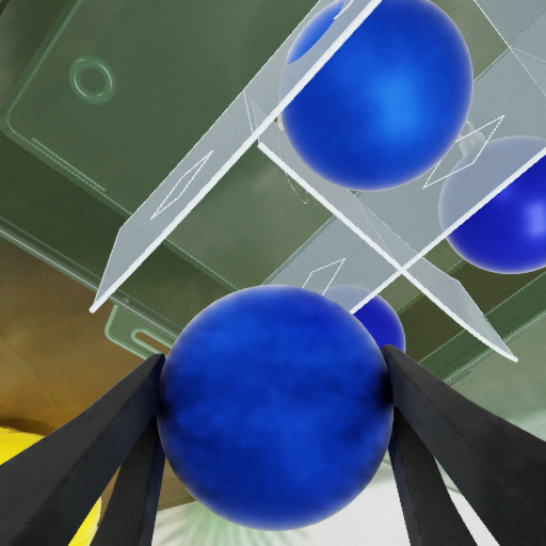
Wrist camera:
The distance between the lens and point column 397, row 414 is 10.5 cm.
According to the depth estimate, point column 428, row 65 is 11.4 cm from the camera.
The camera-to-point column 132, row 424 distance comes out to 8.8 cm.
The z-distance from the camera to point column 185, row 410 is 9.2 cm.
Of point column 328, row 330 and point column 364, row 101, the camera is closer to point column 328, row 330.
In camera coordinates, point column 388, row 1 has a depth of 11.8 cm.
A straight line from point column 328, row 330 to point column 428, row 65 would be 7.1 cm long.
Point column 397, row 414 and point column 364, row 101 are 7.6 cm apart.
